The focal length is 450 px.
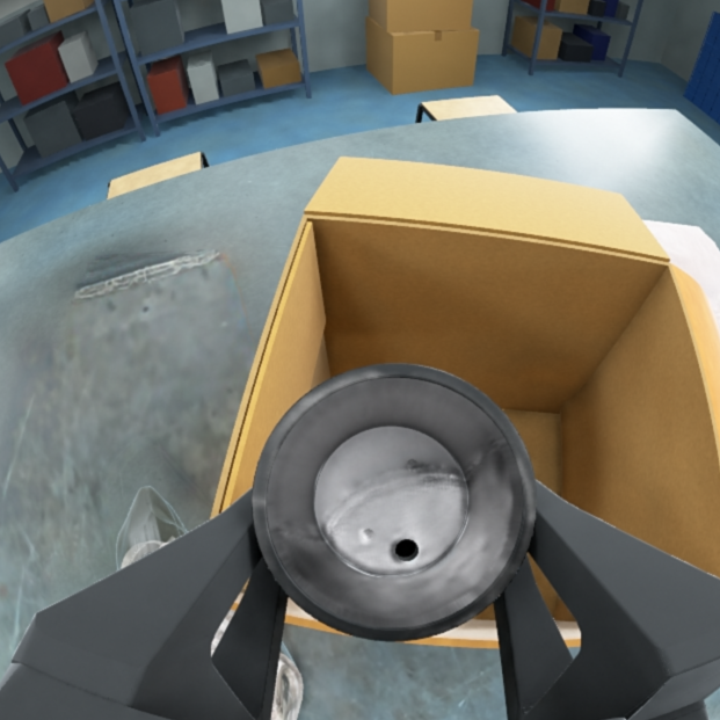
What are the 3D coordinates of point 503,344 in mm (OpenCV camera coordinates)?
(122, -12, 364)

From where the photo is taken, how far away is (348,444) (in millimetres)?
94

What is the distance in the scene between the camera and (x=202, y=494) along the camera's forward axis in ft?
1.419

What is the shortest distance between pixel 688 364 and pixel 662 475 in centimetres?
7.3

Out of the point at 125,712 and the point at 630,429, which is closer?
the point at 125,712

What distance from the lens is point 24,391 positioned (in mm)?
498

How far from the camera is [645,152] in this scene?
2.422 feet

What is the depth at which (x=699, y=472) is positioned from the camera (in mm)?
194

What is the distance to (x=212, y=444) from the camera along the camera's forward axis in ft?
1.513

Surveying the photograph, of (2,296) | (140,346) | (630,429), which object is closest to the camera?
(630,429)

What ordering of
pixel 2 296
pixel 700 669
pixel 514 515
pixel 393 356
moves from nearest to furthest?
pixel 700 669, pixel 514 515, pixel 393 356, pixel 2 296

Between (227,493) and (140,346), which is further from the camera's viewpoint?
(140,346)

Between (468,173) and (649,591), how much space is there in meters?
0.349

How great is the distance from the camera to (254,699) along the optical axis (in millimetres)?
73

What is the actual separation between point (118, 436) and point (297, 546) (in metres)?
0.476

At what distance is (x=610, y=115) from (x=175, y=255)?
38.64 inches

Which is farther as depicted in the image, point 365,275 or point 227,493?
point 365,275

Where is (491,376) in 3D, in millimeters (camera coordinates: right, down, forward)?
(124, 16, 411)

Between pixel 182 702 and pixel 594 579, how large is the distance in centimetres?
5.6

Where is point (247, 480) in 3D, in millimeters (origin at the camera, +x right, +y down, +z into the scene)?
(-55, 59, 207)

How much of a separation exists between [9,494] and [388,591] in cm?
57.7

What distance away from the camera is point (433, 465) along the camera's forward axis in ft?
0.304

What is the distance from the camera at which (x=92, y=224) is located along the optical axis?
66.5cm
